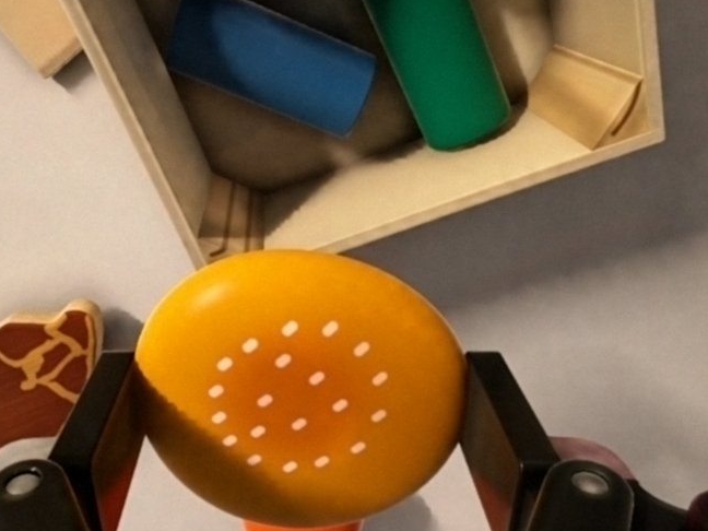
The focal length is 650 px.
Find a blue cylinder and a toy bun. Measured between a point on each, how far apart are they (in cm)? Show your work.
Blue cylinder: pixel (225, 60), depth ≈ 18.8 cm
Toy bun: pixel (376, 375), depth ≈ 12.4 cm
Gap across the image ≈ 9.1 cm
Depth gap = 18.8 - 12.4 = 6.4 cm
Distance = √(gap across the image² + depth gap²) = √(9.1² + 6.4²) = 11.1 cm
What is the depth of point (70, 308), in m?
0.24
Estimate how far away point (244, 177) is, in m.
0.23
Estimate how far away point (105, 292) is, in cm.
26.1
